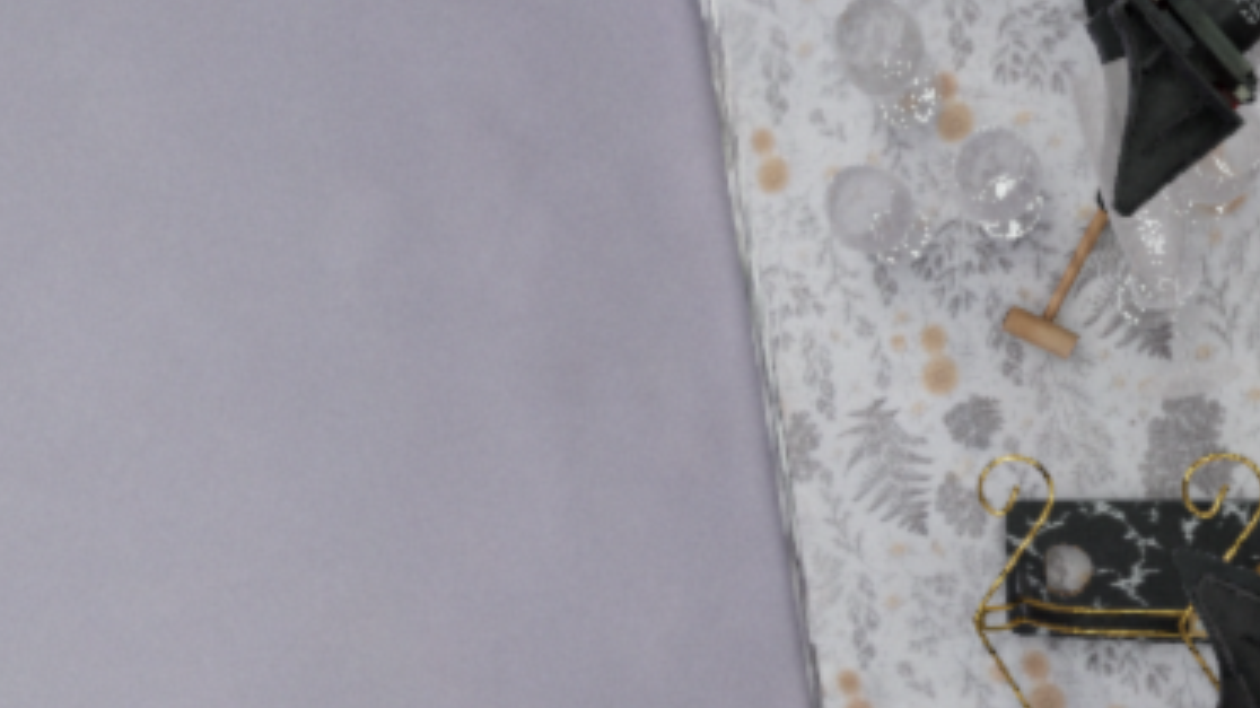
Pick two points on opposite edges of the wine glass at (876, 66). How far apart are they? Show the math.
Real size ≈ 7.3 cm
Edges: (848, 81), (924, 43)
Apparent size = √((924 - 848)² + (81 - 43)²) = 85 px
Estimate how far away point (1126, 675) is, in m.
0.975
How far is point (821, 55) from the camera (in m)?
1.042
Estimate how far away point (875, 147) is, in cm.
102.8
